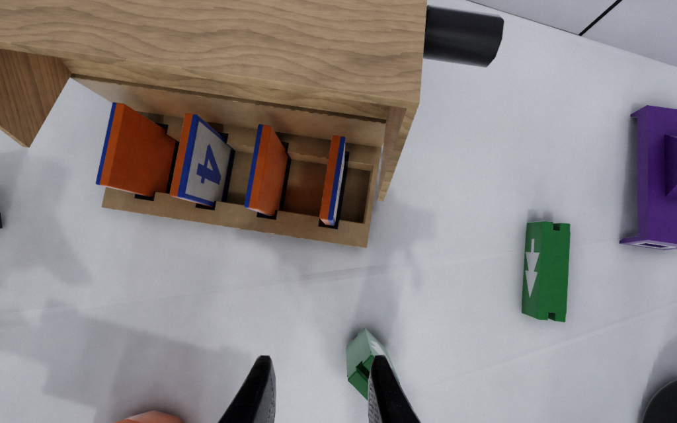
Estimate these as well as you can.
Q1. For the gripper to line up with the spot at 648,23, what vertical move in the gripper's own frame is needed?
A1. 12.8 centimeters up.

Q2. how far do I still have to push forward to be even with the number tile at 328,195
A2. 9.9 centimeters ahead.

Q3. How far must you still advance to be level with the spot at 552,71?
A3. Roughly 21.9 centimeters.

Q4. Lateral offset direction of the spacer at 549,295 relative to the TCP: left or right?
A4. Right, as far as I can tell.

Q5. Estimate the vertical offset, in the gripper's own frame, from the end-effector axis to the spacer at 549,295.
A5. It's 4.9 centimeters down in the gripper's frame.

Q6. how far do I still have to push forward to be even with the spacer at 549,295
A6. I'd say 11.7 centimeters.

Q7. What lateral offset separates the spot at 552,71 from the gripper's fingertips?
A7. Around 17.9 centimeters right.

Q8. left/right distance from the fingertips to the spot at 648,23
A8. About 23.1 centimeters right, I think.

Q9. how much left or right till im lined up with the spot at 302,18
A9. 0.7 centimeters left or so.

